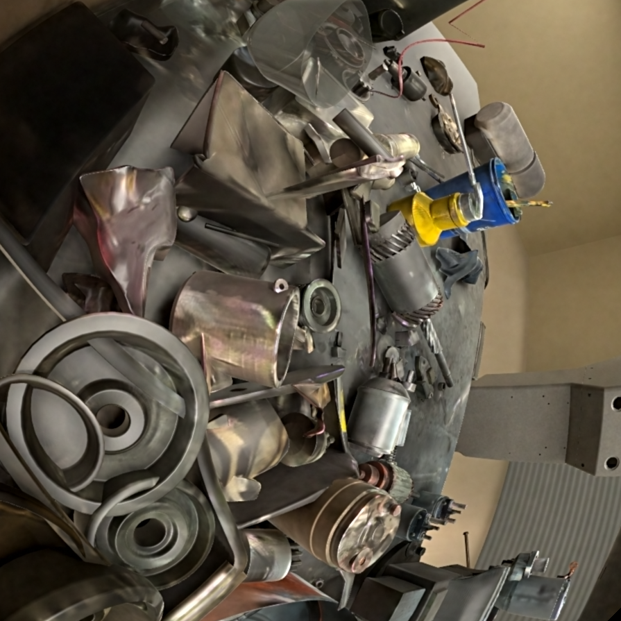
| depth order pixel (x=132, y=397) vs the grey bench vise at (x=459, y=597) - farther | grey bench vise at (x=459, y=597) |
| pixel (x=423, y=594) depth estimate (cm) | 33.1 |
| viewer distance to pixel (x=210, y=536) (cm) | 13.9 |
| pixel (x=230, y=393) to the grey bench vise at (x=459, y=597) dist (cm) | 48.5 |
| pixel (x=230, y=393)-to-pixel (x=421, y=48) depth gap (cm) | 53.0 |
